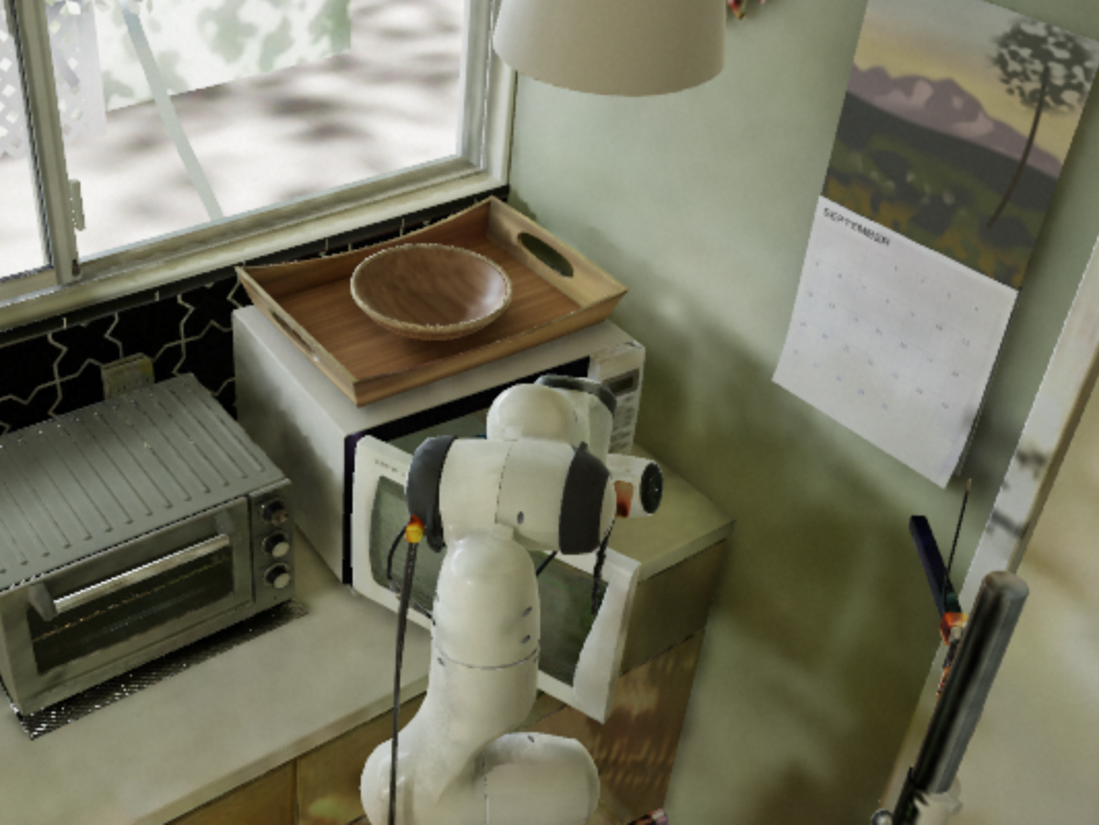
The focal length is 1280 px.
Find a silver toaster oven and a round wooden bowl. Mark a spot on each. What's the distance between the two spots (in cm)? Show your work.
Silver toaster oven: pixel (75, 615), depth ~ 165.8 cm
Round wooden bowl: pixel (454, 300), depth ~ 202.8 cm
Offset across the image ~ 66.7 cm
Depth offset = 202.8 - 165.8 = 37.0 cm
Total distance = sqrt(offset across the image**2 + depth offset**2) = sqrt(66.7**2 + 37.0**2) = 76.3 cm
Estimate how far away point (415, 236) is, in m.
2.15
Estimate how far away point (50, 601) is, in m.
1.57
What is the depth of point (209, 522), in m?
1.70
